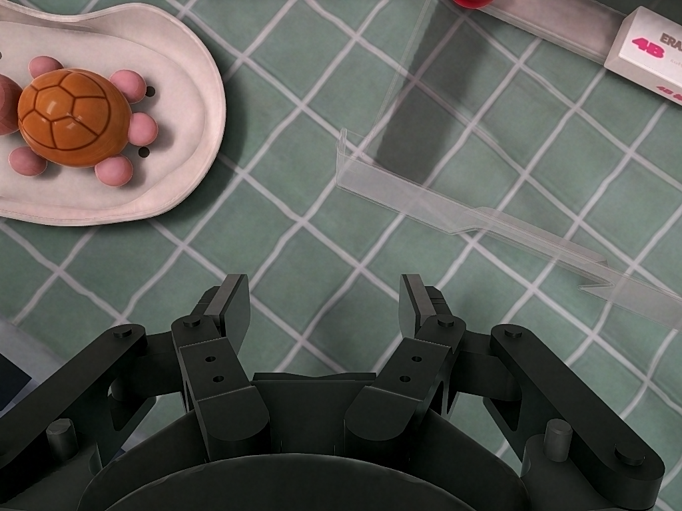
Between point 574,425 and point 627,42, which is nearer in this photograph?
point 574,425

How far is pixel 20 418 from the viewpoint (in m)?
0.10

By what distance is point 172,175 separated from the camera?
0.24m

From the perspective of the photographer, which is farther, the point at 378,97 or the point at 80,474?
the point at 378,97

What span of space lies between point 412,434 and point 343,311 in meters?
0.15

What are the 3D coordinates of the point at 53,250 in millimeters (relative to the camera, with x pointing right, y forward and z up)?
(-143, 238, 2)

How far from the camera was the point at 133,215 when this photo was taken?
227mm

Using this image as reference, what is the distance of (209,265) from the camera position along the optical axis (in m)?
0.24

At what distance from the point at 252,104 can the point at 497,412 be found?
0.626ft

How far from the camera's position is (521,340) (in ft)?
0.43

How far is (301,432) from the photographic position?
0.327 ft

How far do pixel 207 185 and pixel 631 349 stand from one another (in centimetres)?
23.7

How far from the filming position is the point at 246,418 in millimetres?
91

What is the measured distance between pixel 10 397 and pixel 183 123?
47.5 cm

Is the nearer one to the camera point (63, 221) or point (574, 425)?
point (574, 425)

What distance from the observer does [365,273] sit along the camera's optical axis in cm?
24.8

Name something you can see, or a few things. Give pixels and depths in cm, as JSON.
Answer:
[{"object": "turtle toy", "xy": [66, 102], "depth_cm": 20.8}]

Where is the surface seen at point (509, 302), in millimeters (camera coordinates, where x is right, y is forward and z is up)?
(89, 251, -25)
